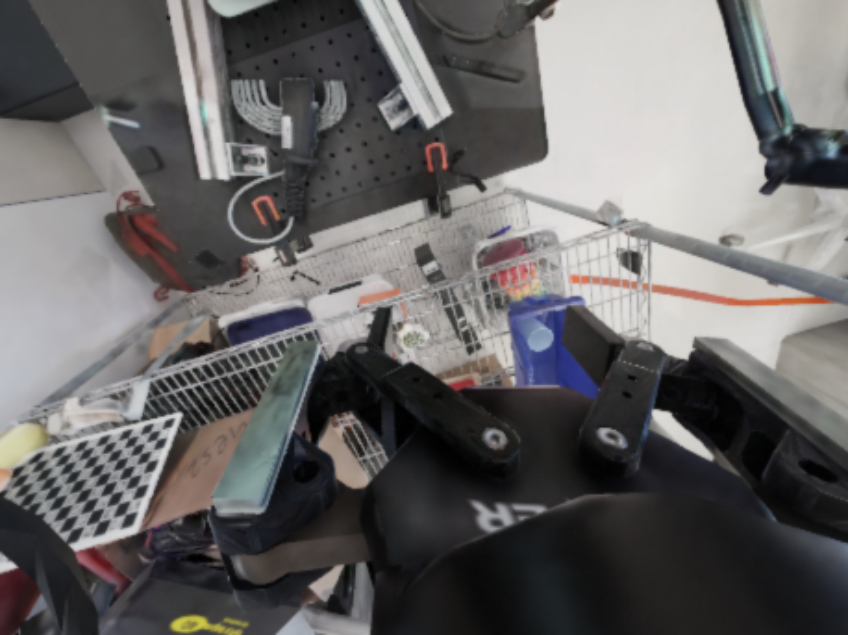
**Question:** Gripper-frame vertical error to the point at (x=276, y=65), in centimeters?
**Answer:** 20.1 centimeters up

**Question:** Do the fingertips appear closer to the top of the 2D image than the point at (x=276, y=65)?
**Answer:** No

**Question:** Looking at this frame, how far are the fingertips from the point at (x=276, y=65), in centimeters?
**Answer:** 44.3 centimeters

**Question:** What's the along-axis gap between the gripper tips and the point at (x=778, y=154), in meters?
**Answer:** 0.084 meters

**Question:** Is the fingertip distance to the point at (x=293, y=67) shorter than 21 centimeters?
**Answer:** No

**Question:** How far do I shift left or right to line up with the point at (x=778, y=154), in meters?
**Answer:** 0.219 meters right

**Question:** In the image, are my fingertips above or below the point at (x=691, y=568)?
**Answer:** Above

